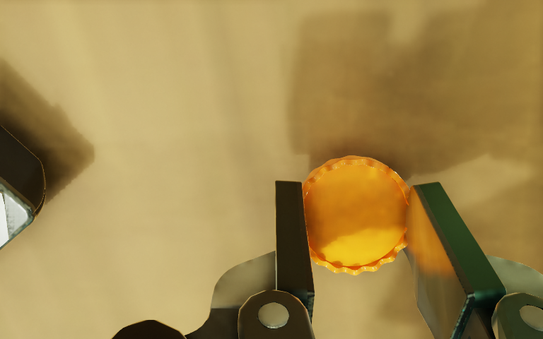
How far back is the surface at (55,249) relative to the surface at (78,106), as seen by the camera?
Roughly 2.0 cm.
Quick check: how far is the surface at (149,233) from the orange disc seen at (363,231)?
Roughly 7.6 cm.
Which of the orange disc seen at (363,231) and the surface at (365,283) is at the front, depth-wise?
The orange disc seen at (363,231).
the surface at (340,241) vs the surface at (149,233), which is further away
The surface at (149,233).
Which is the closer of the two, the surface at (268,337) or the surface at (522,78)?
The surface at (268,337).
